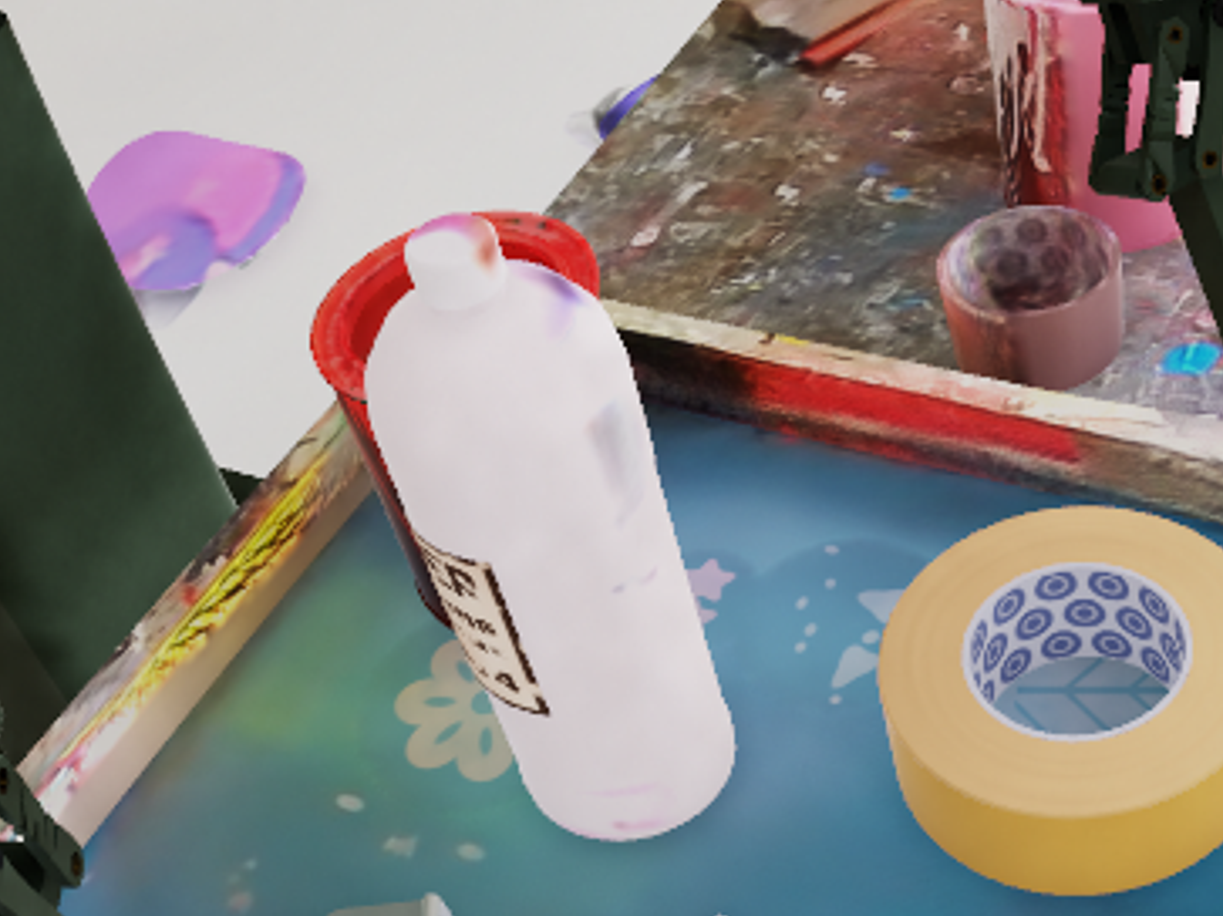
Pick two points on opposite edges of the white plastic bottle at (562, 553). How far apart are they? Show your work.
Real size ≈ 7.8 cm
Edge pixels: (438, 593), (670, 519)
Apparent size = √((670 − 438)² + (593 − 519)²) = 244 px
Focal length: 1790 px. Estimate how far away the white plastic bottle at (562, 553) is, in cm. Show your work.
Distance = focal length × real size / apparent size = 1790 × 7.8 / 244 = 57.2 cm
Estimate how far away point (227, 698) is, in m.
0.711
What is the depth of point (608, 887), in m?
0.620
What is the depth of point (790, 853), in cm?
62.2
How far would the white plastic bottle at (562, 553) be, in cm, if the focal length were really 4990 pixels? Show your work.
Distance = focal length × real size / apparent size = 4990 × 7.8 / 244 = 159.5 cm
